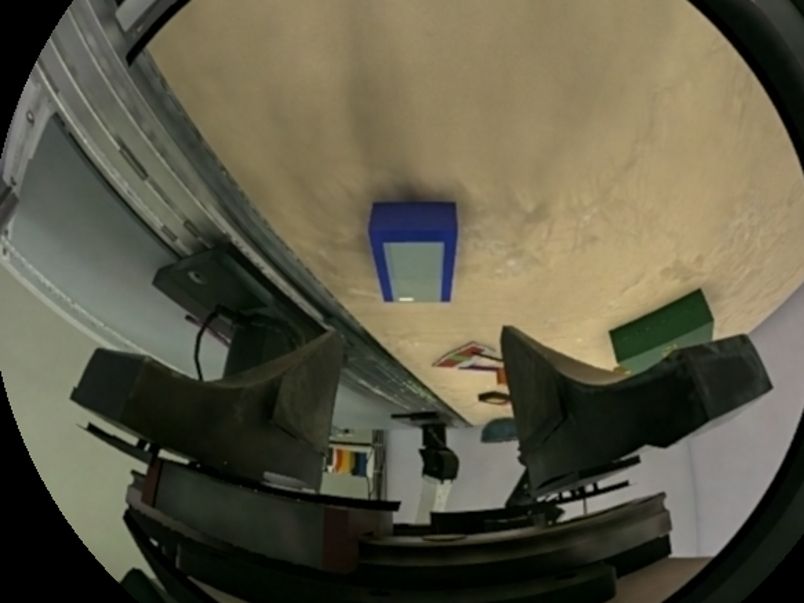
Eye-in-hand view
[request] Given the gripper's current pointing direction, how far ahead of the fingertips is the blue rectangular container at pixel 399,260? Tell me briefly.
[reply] 1.8 inches forward.
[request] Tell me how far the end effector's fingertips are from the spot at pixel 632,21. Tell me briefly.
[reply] About 6.6 inches.
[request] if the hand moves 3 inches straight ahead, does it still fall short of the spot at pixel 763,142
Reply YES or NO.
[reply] NO.
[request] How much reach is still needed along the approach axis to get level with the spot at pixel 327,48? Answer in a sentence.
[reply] That'd be 2.0 inches.
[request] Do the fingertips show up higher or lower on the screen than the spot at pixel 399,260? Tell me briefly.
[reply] In the frame, the fingertips appear lower than the spot at pixel 399,260.
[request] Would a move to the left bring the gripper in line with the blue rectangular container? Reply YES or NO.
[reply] YES.
